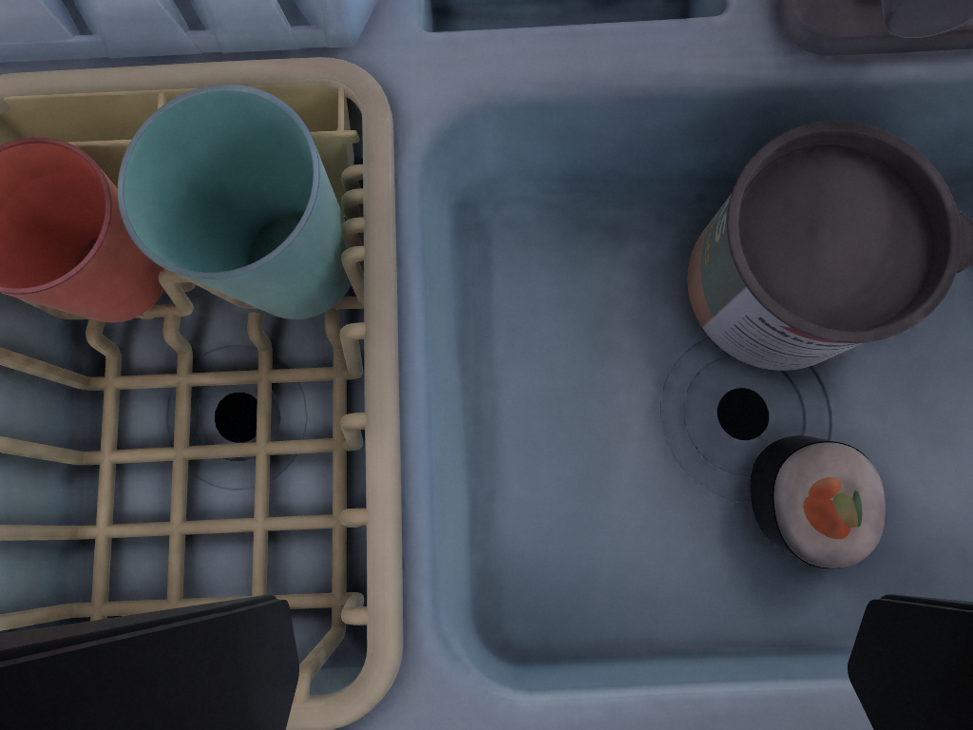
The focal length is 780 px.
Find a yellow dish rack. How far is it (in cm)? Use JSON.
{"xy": [77, 110], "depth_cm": 23.7}
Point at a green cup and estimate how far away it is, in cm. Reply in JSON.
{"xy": [216, 189], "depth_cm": 22.9}
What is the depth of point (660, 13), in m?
0.279
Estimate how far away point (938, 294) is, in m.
0.218
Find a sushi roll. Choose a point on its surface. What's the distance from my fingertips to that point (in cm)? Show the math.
Where the fingertips would meet: pixel (575, 631), depth ~ 8.5 cm
Sushi roll: pixel (844, 520), depth ~ 22.8 cm
Ahead = object depth - fingertip depth = 22.8 - 8.5 = 14.3 cm
Right of the fingertips ~ 9.5 cm
Down from the fingertips ~ 1.6 cm
Straight-line distance = sqrt(ahead**2 + right**2 + down**2) = sqrt(14.3**2 + 9.5**2 + 1.6**2) = 17.2 cm
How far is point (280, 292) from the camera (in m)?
0.212
